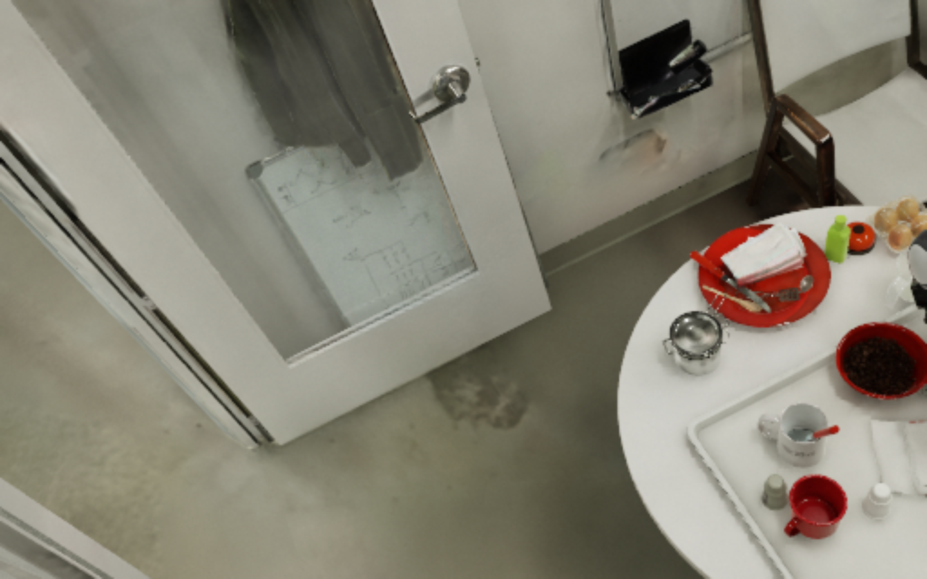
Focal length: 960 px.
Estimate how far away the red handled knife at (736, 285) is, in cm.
198.7
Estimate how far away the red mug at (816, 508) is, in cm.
163.5
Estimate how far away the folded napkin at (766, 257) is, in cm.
207.6
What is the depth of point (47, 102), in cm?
180.5
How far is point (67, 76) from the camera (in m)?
1.787
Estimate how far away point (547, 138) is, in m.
2.603
